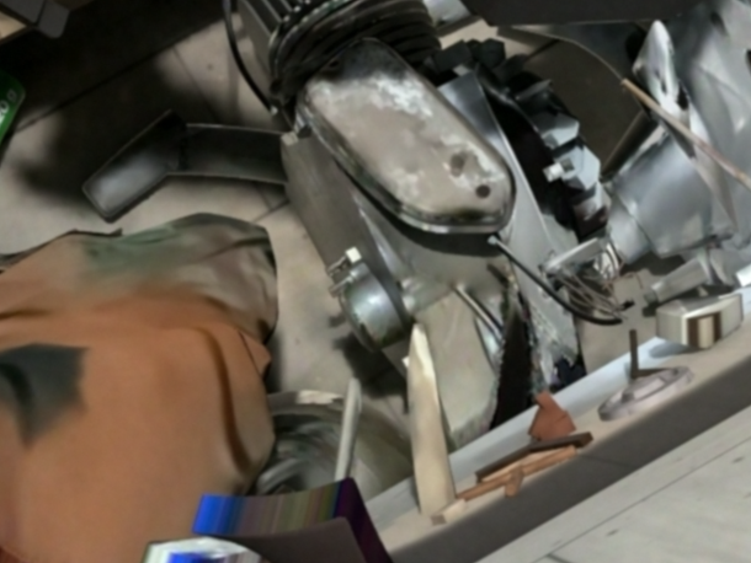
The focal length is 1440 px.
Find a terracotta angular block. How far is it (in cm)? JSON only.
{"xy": [549, 418], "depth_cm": 84.1}
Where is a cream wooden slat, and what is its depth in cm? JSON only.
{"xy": [436, 481], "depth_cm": 81.4}
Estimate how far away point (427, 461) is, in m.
0.816
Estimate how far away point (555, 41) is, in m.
1.343
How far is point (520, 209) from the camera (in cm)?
105.5
